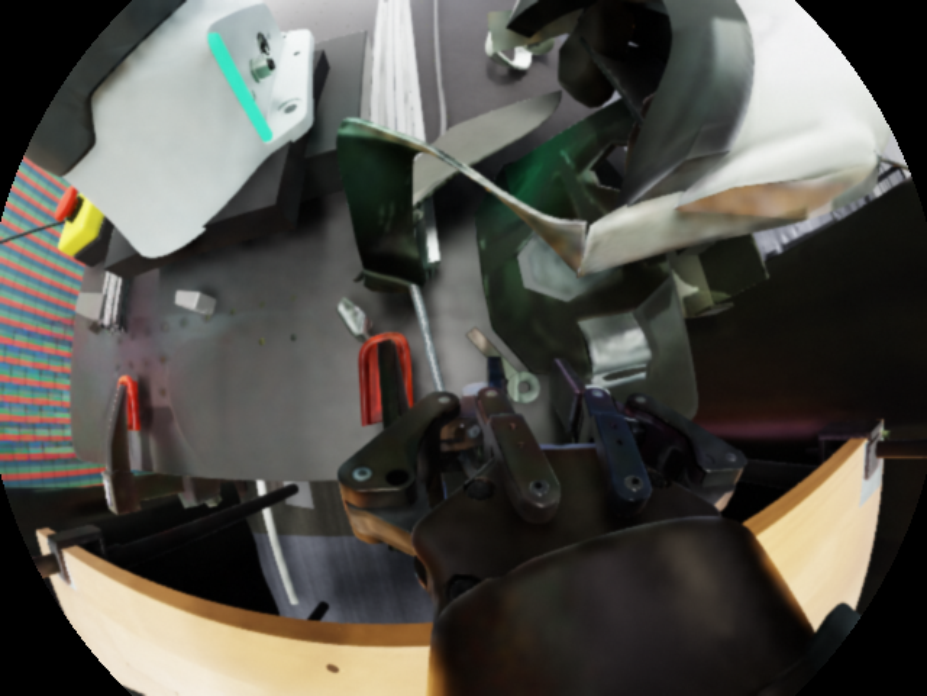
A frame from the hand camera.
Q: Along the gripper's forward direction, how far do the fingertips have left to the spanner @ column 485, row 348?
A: About 0.017 m
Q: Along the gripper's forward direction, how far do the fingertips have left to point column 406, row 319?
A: About 0.028 m
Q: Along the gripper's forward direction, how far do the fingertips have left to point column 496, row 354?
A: About 0.016 m
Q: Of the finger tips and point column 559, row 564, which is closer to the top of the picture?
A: The finger tips
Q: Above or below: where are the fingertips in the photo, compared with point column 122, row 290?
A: Below
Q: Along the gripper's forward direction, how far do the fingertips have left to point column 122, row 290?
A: About 0.027 m
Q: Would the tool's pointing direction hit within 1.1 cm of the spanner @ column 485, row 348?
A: No
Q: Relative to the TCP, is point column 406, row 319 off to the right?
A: No
